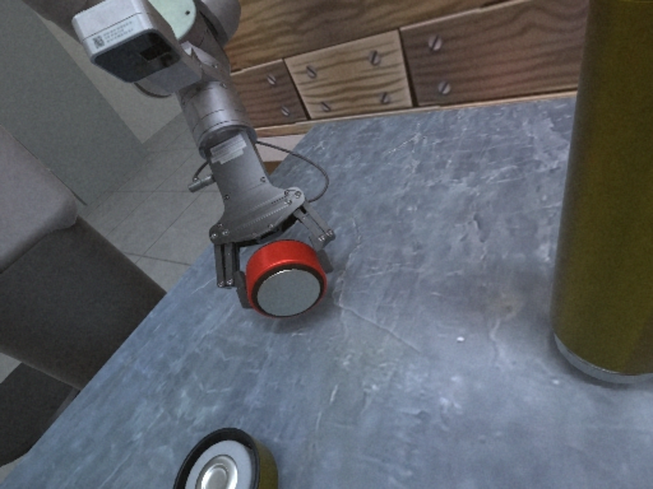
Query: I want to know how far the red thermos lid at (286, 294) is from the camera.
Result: 27.7 centimetres
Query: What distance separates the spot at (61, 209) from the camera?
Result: 37.1 centimetres
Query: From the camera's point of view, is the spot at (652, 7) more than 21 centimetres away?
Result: nope
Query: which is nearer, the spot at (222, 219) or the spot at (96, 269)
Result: the spot at (222, 219)
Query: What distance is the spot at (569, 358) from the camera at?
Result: 21.8 centimetres
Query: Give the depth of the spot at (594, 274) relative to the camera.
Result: 15.1 centimetres
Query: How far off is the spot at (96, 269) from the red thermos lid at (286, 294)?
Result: 27.3 centimetres
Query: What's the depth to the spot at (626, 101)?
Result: 10.1 centimetres
